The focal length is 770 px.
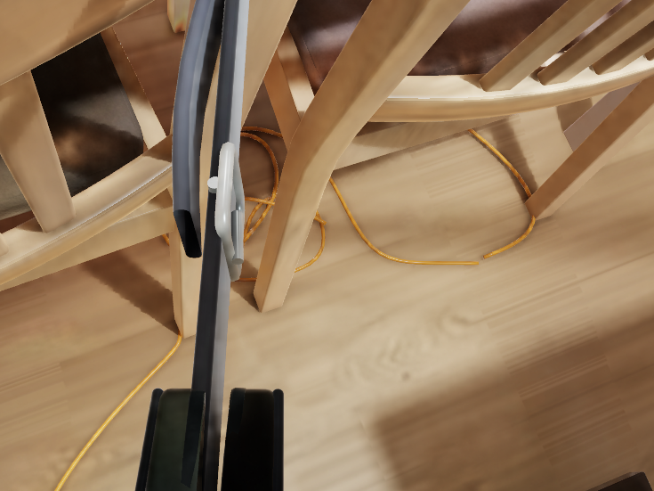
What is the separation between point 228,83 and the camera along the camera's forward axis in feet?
0.412

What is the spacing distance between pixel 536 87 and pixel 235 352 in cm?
59.8

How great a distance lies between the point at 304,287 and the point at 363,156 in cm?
39.0

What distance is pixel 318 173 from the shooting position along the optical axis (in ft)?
2.246

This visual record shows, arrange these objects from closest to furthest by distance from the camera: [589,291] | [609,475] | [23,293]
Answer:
[23,293], [609,475], [589,291]

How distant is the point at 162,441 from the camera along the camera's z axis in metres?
0.092

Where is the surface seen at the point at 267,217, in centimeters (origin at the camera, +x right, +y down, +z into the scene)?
(-8.6, -4.0, 111.0)

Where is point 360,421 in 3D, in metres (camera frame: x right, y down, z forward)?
(0.046, 0.240, 1.049)

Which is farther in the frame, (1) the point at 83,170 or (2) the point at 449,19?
(1) the point at 83,170

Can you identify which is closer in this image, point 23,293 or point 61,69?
point 61,69

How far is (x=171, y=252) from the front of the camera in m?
0.792

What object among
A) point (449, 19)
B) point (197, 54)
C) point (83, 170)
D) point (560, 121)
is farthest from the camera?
point (560, 121)

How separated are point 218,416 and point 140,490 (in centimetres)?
2.1

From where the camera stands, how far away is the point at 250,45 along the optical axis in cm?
34.3

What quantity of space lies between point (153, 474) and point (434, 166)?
1.124 metres

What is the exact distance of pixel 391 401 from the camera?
3.495 feet

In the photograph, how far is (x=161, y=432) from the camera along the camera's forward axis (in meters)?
0.093

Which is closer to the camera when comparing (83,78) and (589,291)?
(83,78)

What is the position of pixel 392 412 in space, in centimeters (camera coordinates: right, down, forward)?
(9.1, 23.0, 106.1)

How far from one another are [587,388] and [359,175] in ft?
1.484

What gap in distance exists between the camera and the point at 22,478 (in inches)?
37.11

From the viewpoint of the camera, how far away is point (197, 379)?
0.326 ft

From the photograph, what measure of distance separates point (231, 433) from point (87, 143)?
555mm
